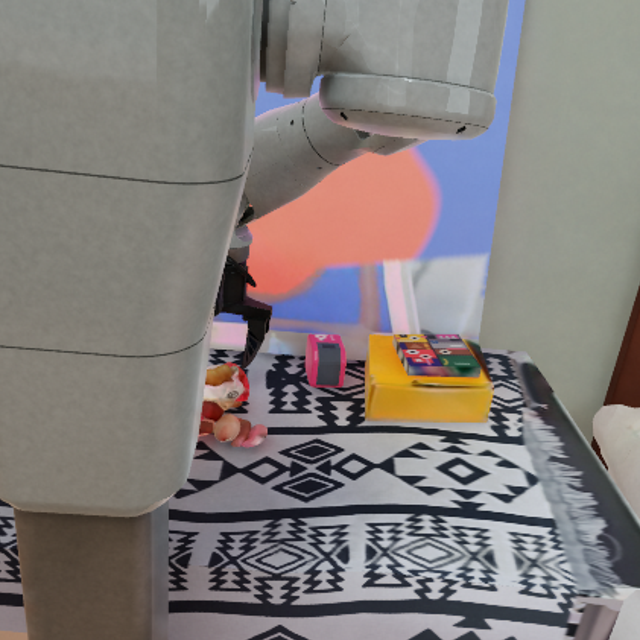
Looking through the camera, the yellow cardboard box seen at 438,402 is about 105.7cm away.
The pink pencil sharpener seen at 324,350 is at a depth of 112.5cm.
Seen from the camera, the doll seen at 242,427 lies further off than the surface at 25,461 by about 48.5cm.
The depth gap between the surface at 31,513 and the farther surface at 487,145 is 64.8cm.
Of the pair the surface at 313,17 and the colourful flat square seen at 417,361, the one farther out is the colourful flat square seen at 417,361.
The z-distance from the camera to the surface at 72,554 is 55.6cm.
